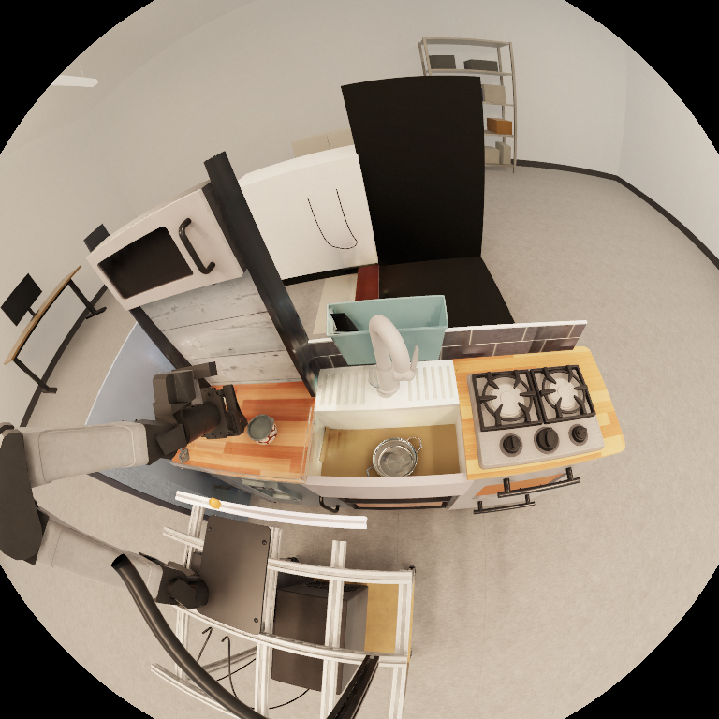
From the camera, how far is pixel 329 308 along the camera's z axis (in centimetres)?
53.7

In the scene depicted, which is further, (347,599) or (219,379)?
(219,379)

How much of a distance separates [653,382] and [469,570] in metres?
1.30

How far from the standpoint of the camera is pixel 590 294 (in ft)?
4.37

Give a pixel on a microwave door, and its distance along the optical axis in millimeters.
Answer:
(181,256), 360 millimeters

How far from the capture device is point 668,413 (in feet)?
2.58

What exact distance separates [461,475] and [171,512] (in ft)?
4.31

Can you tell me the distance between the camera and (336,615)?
314 millimetres

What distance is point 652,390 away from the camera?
885 mm

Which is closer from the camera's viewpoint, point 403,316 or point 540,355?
point 403,316

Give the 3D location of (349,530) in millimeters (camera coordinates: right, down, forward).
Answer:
(-35, 613, 897)

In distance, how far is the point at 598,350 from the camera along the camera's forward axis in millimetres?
1103

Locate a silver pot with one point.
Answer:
(403, 451)

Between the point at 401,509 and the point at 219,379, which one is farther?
the point at 401,509

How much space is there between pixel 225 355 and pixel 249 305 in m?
0.19

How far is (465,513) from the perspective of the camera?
2.801 ft

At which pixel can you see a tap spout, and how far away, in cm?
[383, 344], 48.9 cm

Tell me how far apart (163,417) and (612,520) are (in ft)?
4.60

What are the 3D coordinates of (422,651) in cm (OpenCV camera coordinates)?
(20.8, 95.9, 56.8)

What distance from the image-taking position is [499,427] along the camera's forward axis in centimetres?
49.3
